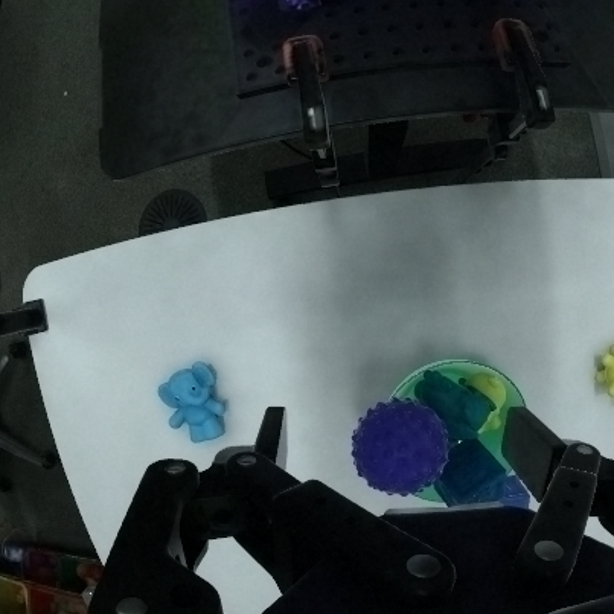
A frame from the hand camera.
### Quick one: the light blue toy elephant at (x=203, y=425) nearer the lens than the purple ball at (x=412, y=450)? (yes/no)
no

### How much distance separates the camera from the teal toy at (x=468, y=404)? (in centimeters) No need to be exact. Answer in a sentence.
From where the picture was taken, the teal toy at (x=468, y=404) is about 34 centimeters away.

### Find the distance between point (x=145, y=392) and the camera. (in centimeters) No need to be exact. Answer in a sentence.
Point (x=145, y=392) sits 50 centimeters from the camera.

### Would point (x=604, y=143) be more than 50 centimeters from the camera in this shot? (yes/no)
yes

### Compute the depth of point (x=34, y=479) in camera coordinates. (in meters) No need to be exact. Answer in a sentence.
The range from the camera to point (x=34, y=479) is 1.31 meters.

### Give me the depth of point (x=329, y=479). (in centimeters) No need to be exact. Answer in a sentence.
Measured from the camera, point (x=329, y=479) is 48 centimeters away.

